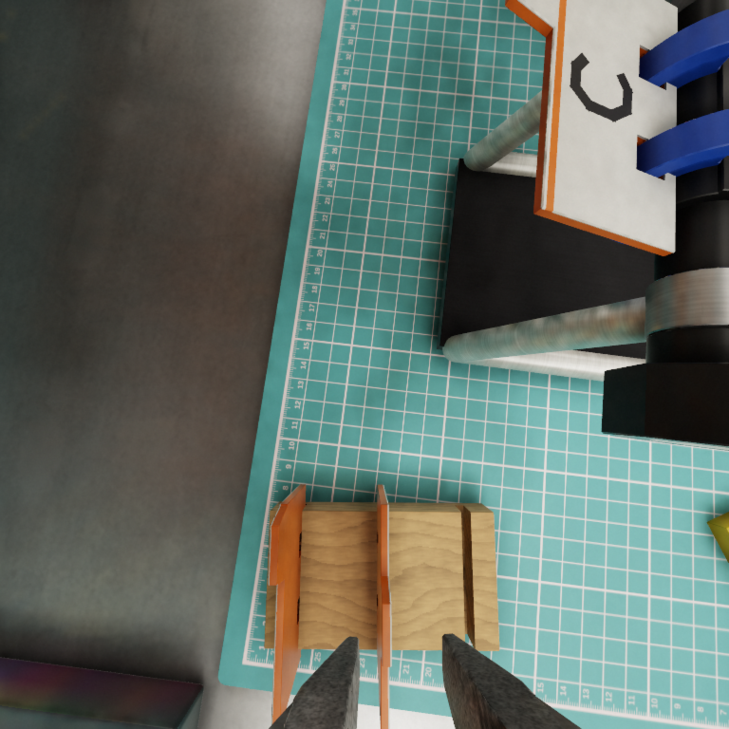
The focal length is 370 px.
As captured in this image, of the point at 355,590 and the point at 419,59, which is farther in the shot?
the point at 419,59

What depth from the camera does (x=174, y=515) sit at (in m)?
0.177

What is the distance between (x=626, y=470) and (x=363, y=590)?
13.6 centimetres

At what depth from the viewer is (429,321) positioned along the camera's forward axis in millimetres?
187

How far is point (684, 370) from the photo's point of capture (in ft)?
0.264

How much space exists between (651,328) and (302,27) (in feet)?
0.824

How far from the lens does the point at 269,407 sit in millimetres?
182

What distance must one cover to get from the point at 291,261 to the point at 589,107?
5.51 inches

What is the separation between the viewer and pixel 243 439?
0.182m

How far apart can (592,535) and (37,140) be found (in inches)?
14.13

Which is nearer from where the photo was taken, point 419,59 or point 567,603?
point 567,603

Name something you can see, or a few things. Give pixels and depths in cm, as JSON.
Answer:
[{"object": "orange-edged plate", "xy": [287, 514], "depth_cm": 13.0}]

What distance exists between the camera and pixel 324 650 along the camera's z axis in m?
0.165

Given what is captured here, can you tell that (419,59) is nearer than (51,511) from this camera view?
No

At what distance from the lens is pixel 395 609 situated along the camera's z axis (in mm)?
151

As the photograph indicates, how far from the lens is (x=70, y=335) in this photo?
19.0cm

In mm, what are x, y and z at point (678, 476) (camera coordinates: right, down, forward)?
(150, 54, 176)

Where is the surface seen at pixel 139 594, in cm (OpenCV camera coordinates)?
(-10.6, 10.8, 17.2)
